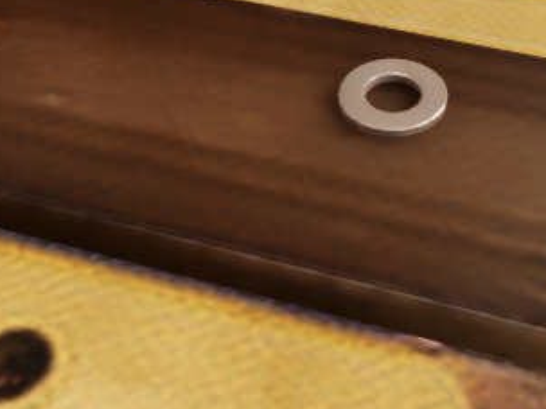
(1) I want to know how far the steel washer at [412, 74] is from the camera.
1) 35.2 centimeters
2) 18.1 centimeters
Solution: 2
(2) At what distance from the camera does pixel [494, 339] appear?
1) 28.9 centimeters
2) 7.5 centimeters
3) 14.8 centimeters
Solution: 3
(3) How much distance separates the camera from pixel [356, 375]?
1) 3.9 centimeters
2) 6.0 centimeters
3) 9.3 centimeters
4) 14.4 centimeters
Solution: 4
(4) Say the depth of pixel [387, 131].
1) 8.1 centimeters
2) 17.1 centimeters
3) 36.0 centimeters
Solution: 2
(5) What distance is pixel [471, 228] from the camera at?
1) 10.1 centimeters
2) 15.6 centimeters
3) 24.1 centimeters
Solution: 2
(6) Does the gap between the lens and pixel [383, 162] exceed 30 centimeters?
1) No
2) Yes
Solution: 1
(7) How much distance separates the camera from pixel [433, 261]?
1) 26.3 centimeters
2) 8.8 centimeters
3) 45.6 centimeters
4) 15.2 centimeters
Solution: 4
